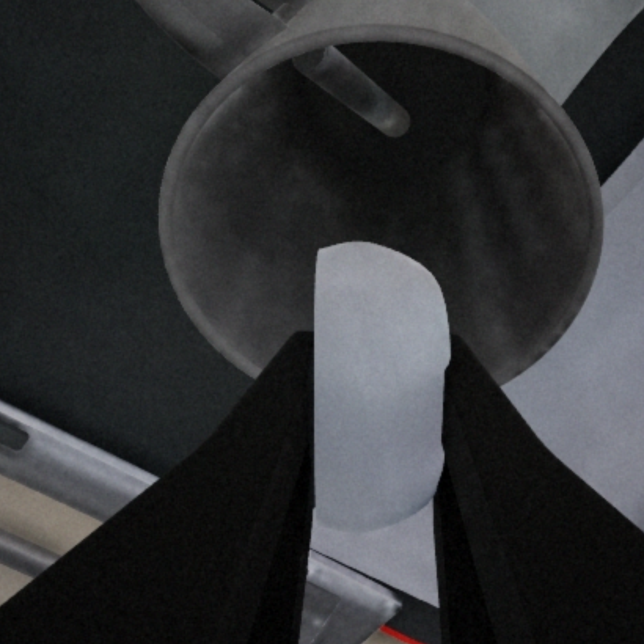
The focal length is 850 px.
The distance of the white rounded slab seen at (371,343) from the point at (380,80) is about 161 mm.
In this image, the point at (22,363) is behind the point at (402,379) by roughly 214 mm.
The range from the camera to the white rounded slab seen at (371,343) is 95 mm.
In this image, the depth of the point at (621,355) is roughly 289 mm.
The range from the camera to the dark grey rod seen at (340,79) is 191 mm.
